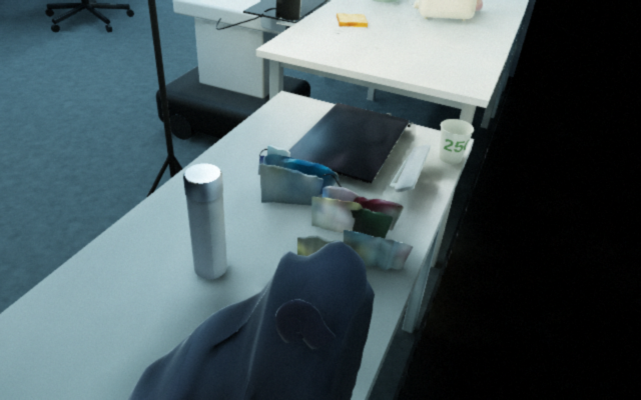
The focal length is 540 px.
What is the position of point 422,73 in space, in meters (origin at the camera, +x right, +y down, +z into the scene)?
(0.337, -0.420, 1.784)

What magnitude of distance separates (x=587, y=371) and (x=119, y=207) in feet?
6.241

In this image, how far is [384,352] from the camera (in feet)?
2.925

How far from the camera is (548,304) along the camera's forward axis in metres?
2.006

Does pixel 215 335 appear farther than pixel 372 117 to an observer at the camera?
No

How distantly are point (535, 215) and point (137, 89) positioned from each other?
7.647 feet

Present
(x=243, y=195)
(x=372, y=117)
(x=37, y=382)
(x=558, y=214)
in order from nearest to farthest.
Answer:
(x=37, y=382)
(x=243, y=195)
(x=372, y=117)
(x=558, y=214)

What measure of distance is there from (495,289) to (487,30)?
1.035 m

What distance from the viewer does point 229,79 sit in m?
2.697

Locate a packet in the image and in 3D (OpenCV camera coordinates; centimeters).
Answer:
[399, 254], at (15.2, 10.6, 104.0)

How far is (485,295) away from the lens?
2024 mm

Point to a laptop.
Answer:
(347, 150)

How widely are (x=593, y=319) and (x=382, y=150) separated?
1177 mm

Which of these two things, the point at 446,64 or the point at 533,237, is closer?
the point at 446,64

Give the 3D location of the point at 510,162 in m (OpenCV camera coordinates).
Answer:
(0.989, -0.196, 2.804)

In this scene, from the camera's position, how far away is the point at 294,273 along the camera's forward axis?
0.525 meters

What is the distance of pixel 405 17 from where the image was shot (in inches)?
88.36

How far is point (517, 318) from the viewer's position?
1.941 metres

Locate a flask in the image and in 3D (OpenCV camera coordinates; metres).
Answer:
(202,231), at (-0.203, 0.054, 0.927)

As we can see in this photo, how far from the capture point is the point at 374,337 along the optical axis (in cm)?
91.5

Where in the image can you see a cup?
[451, 145]

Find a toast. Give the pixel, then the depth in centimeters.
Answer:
(344, 20), 212.6 centimeters
